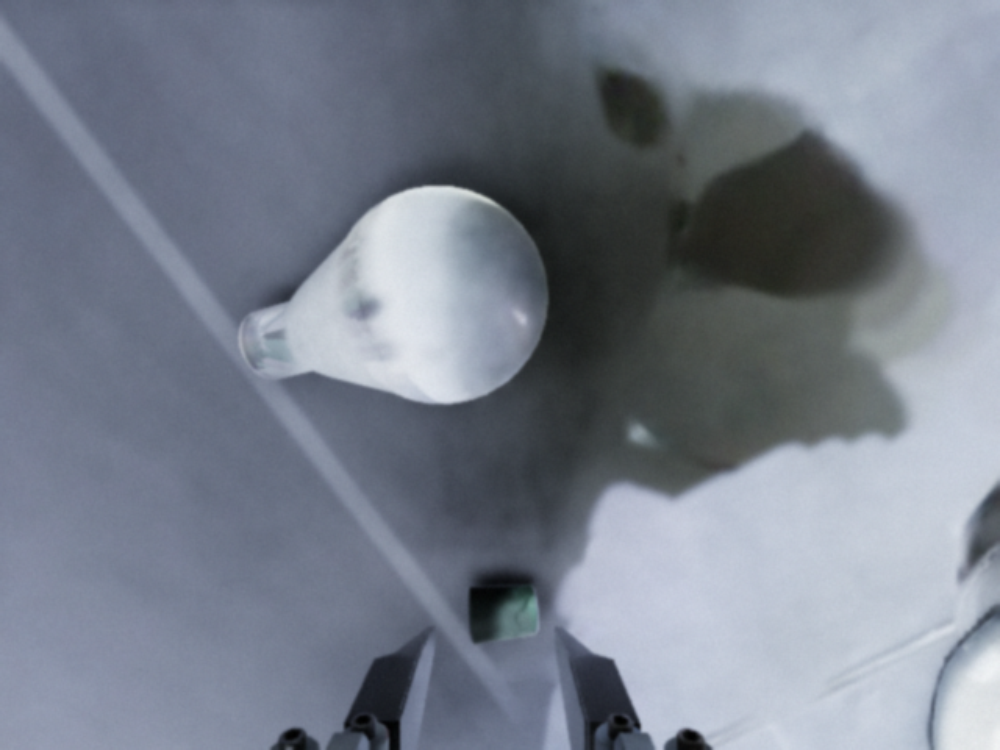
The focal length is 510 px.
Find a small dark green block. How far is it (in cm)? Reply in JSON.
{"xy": [502, 621], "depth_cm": 17.9}
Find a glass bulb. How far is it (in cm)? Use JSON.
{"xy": [457, 292], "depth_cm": 11.1}
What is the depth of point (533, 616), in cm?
18.0
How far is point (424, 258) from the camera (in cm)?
11.0
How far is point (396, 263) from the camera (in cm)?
11.1
